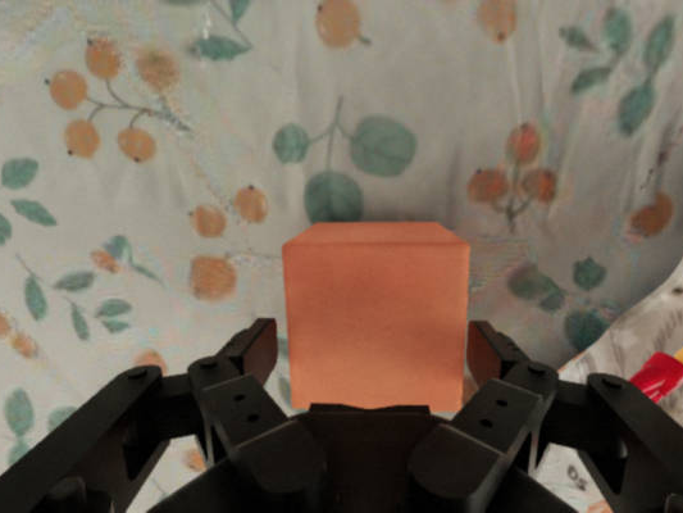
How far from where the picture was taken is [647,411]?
76 mm

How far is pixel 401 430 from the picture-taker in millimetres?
75

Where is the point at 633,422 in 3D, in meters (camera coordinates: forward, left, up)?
(0.072, -0.068, -0.039)

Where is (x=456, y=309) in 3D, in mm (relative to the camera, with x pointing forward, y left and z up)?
(122, -44, -20)

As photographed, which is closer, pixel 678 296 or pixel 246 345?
pixel 246 345

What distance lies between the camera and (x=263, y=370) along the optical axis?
132mm

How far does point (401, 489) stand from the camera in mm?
59

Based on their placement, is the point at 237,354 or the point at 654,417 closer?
the point at 654,417

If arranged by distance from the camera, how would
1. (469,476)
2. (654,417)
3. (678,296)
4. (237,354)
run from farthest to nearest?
(678,296)
(237,354)
(654,417)
(469,476)

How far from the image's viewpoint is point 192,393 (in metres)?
0.098

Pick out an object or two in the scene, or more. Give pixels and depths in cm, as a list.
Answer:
- orange cube block [356,286]: 12.5 cm

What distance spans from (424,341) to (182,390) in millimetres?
84

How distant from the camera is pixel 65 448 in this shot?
2.89 inches

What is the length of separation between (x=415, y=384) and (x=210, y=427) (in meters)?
0.080

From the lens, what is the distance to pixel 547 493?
0.190 ft

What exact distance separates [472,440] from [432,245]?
0.071 m

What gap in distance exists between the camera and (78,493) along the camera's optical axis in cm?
6.4

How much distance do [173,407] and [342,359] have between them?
2.34 inches
